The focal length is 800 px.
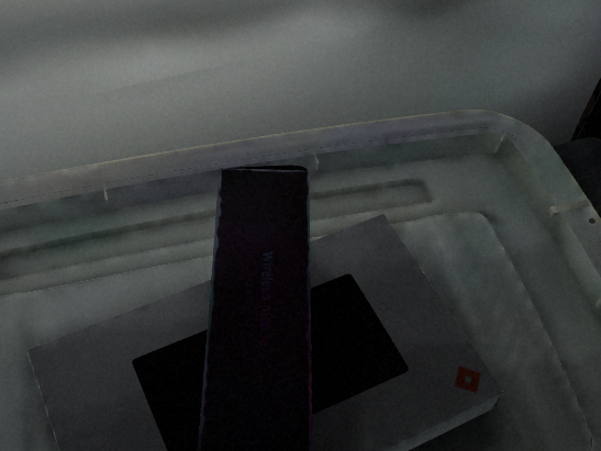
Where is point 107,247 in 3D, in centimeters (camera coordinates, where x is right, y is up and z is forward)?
(-9.8, -1.1, 40.5)

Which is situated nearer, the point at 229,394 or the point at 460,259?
the point at 229,394

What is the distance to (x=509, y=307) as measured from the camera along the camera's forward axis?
0.390 meters

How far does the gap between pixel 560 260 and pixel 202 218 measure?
18.6 cm

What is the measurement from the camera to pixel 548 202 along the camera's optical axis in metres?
0.425

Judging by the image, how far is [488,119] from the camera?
453 millimetres

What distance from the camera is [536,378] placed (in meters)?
0.369

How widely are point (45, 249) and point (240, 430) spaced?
0.626ft

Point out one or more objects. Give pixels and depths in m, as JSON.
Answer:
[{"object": "small dark box", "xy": [251, 403], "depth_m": 0.259}]

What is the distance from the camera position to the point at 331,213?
42.6cm

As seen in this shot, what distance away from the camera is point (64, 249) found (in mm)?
402

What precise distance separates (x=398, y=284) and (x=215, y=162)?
12.4 centimetres

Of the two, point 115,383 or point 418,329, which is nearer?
point 115,383

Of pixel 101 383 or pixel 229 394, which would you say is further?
pixel 101 383

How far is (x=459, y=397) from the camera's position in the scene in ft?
1.093

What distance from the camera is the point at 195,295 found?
353 millimetres

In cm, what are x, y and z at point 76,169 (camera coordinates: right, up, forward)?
(-11.6, 2.9, 41.5)

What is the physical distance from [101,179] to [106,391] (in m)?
0.129
